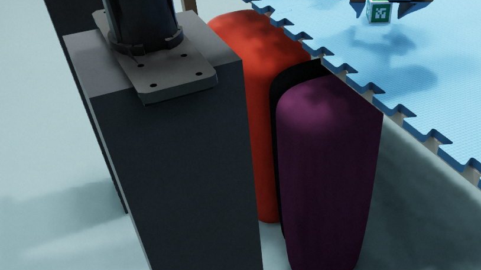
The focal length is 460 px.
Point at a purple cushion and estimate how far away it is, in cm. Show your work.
Location: (323, 176)
Edges: (279, 180), (374, 180)
Size in pixels = 374 - 279 = 95 px
Actual size ≈ 16.5 cm
Depth = focal length × actual size / size in pixels = 460 × 16.5 / 95 = 79.9 cm
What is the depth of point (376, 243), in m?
1.038
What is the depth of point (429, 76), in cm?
57.5
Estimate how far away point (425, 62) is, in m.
0.601
